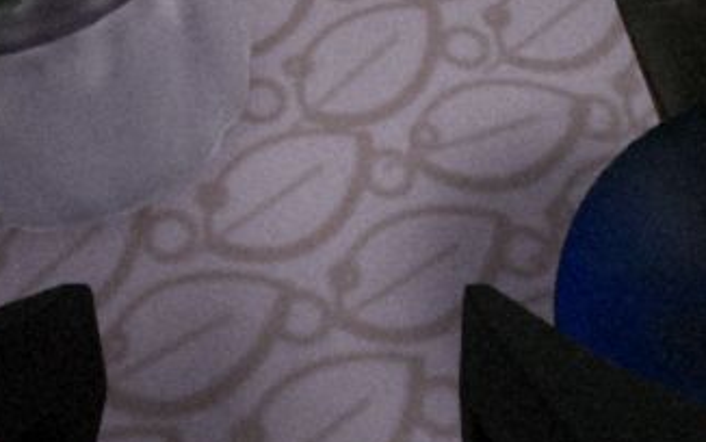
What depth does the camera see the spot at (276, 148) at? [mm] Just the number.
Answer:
261
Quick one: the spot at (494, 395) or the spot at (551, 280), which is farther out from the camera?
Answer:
spot at (551, 280)
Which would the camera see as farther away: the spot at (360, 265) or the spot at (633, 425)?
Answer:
spot at (360, 265)
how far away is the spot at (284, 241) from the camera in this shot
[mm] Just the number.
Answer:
249
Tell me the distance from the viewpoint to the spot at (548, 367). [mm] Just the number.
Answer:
68
